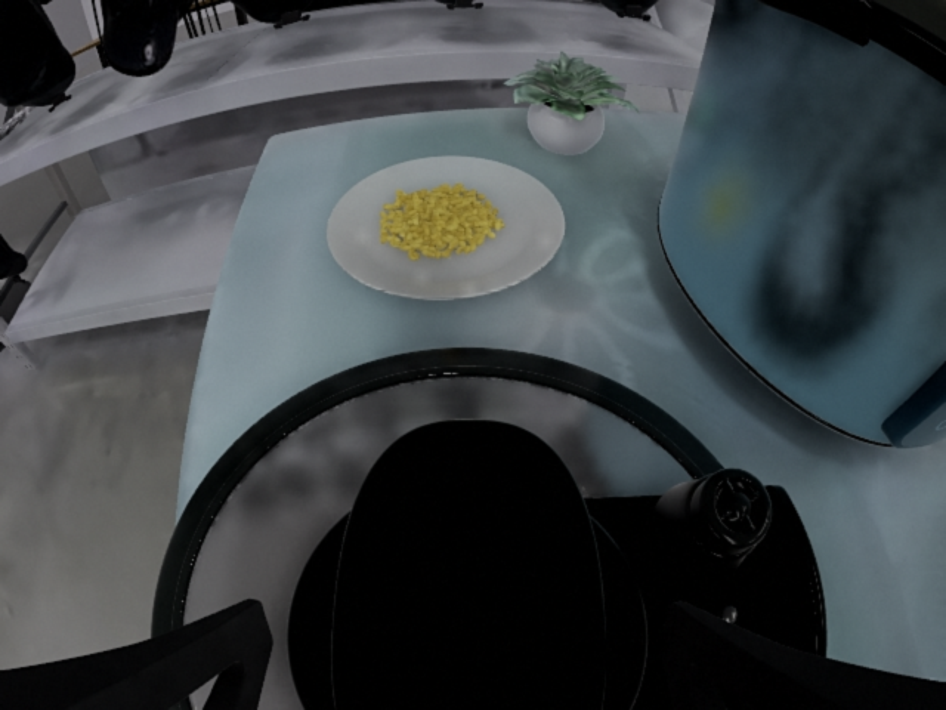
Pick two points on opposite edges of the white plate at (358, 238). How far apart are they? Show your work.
Real size ≈ 15.0 cm
Opposite edges: (327, 227), (564, 227)
Size in pixels = 564 - 327 = 237 px
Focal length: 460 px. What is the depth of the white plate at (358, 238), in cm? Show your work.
Depth = focal length × real size / size in pixels = 460 × 15.0 / 237 = 29.1 cm
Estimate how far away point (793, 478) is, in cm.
18.8
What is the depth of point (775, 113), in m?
0.13
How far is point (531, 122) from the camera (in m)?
0.35
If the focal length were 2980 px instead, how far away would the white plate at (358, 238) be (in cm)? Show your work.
Depth = focal length × real size / size in pixels = 2980 × 15.0 / 237 = 188.6 cm
